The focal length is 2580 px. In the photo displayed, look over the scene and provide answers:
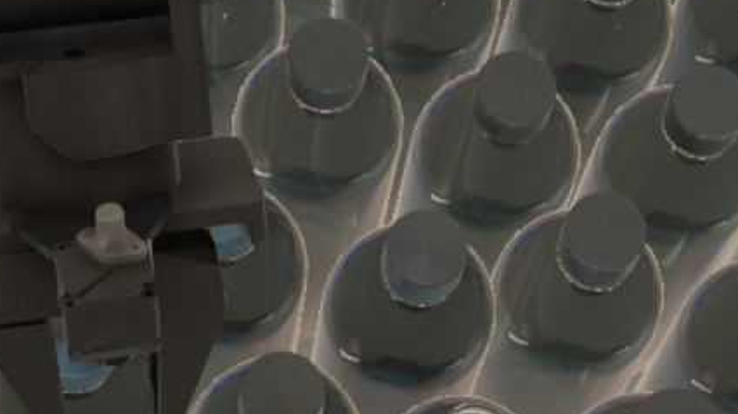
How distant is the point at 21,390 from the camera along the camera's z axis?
2.551ft

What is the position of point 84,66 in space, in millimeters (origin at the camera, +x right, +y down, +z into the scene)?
(-81, -40, 739)

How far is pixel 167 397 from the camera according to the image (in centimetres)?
79.0

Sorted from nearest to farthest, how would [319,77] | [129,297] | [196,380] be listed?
[129,297], [196,380], [319,77]

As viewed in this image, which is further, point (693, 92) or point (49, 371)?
point (693, 92)

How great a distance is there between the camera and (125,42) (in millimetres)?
753

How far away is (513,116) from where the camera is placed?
35.07 inches

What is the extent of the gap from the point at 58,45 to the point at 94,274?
0.091m

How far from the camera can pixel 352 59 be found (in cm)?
89.1

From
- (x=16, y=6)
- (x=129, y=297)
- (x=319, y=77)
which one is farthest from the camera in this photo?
(x=319, y=77)

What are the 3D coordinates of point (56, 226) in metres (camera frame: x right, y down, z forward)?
(-0.090, 0.005, 0.747)

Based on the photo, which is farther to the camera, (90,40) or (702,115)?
(702,115)

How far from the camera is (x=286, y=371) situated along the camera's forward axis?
2.785 feet

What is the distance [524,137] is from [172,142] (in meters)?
0.170

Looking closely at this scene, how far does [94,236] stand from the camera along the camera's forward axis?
2.297 ft

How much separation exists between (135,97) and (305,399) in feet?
0.472

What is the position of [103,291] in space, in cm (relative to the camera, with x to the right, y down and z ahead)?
(-7.0, 2.2, 68.8)

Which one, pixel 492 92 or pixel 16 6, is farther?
pixel 492 92

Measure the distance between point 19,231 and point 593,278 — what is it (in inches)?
8.63

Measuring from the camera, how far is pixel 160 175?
0.771m

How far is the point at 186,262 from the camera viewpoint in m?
0.768
